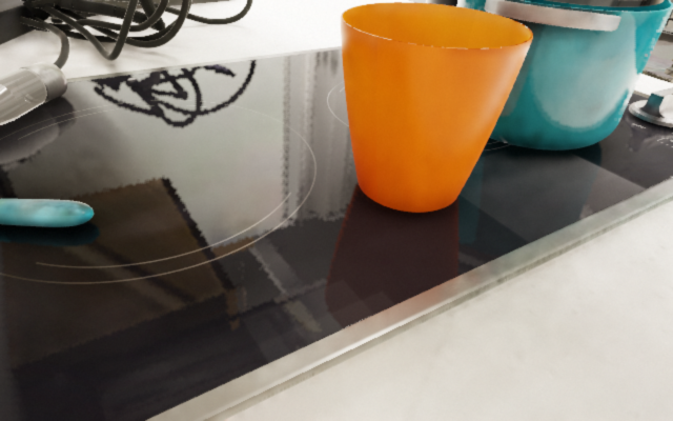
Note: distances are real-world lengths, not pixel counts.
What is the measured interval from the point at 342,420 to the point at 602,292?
119 millimetres

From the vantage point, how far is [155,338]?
0.149 m

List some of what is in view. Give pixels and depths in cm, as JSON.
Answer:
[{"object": "coiled black cable", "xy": [182, 11], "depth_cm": 38.8}, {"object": "utensil", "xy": [53, 209], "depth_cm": 18.7}, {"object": "orange cup", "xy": [426, 93], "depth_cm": 17.0}]

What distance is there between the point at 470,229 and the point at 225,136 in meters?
0.149

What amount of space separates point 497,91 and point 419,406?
117 mm

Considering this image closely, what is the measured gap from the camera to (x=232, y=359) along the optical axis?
14.4 centimetres

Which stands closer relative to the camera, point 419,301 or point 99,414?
point 99,414

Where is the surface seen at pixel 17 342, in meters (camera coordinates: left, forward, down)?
(0.100, 0.145, 0.041)

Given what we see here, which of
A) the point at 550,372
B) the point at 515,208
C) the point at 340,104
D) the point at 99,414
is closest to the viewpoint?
the point at 99,414

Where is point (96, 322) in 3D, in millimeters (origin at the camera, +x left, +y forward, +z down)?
(79, 153, 37)

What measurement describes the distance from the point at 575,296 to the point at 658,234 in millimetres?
74

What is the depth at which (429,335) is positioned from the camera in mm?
162

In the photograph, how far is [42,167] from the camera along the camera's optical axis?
0.230 m

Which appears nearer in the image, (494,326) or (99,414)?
(99,414)

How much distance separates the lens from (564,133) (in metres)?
0.257

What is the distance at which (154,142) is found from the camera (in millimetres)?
258

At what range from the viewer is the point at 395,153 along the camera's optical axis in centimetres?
19.2

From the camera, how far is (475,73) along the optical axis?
0.165 metres
